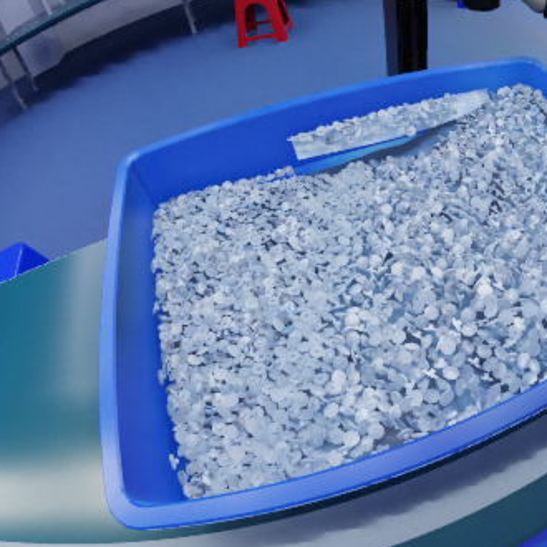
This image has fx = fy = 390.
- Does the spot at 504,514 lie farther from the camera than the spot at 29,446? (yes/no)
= No.
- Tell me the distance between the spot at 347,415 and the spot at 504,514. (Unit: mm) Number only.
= 165
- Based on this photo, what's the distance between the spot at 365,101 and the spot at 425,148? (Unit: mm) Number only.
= 106
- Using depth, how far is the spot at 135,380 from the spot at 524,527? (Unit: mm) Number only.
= 353
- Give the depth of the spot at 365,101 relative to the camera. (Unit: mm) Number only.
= 449
